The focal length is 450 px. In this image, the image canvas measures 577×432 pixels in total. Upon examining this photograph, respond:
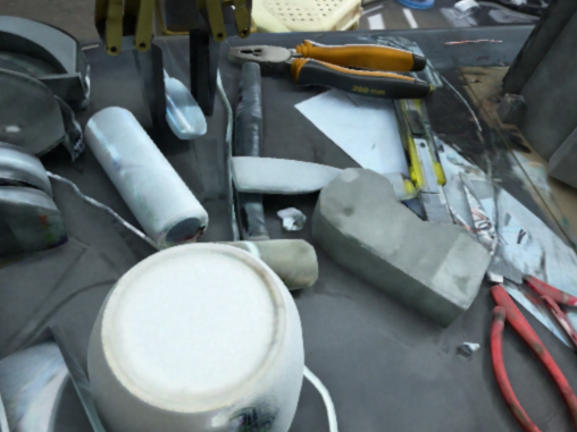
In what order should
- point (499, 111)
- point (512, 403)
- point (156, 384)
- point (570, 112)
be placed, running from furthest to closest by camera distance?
1. point (499, 111)
2. point (570, 112)
3. point (512, 403)
4. point (156, 384)

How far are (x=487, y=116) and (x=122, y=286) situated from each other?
404mm

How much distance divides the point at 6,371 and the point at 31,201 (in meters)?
0.114

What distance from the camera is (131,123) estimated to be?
32.2cm

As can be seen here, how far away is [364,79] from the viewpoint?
0.407 metres

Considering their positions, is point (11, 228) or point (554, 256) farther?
point (554, 256)

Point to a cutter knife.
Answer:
[433, 200]

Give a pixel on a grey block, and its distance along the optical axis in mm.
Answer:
[448, 269], 289 mm

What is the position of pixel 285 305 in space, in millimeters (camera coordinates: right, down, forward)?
(-1, 35, 176)

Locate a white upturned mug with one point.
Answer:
(182,327)

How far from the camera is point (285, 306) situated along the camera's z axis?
0.175 m

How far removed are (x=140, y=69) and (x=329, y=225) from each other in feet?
0.562

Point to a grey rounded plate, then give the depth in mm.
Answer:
(18, 104), 311 mm

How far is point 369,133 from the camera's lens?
40.3 centimetres

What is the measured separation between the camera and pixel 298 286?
0.287m

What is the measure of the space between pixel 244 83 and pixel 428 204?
0.189 metres

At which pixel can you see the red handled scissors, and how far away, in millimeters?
[498,262], 331 millimeters

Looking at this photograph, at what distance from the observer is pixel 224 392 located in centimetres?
15.1

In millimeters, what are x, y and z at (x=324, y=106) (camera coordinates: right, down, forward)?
(33, -103, 419)

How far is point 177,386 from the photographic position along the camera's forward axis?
151mm

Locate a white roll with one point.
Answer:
(131, 167)

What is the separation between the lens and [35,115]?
1.023 feet

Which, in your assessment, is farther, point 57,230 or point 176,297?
point 57,230
